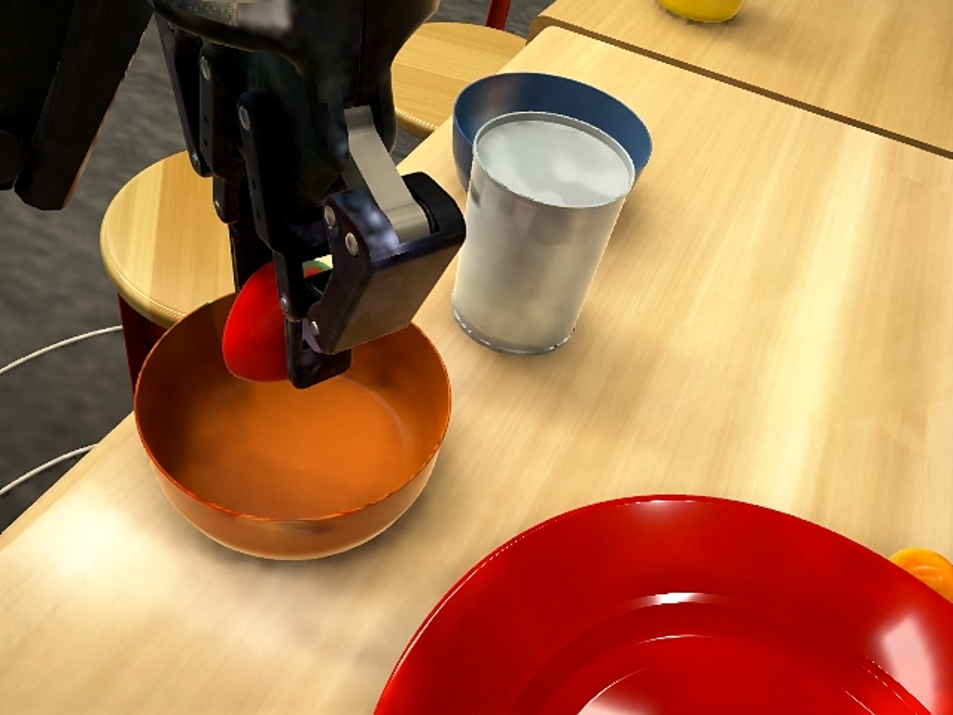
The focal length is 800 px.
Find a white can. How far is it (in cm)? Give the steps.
Pixel: (526, 277)
Opposite edges: (525, 355), (560, 115)
Apparent size = sqrt((560 - 525)^2 + (355 - 115)^2) = 243 px
Actual size: about 11.8 cm
Distance = focal length * actual size / apparent size = 800 * 11.8 / 243 = 38.8 cm
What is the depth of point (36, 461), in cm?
137.6
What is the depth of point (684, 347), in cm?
42.6
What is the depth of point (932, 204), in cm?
56.6
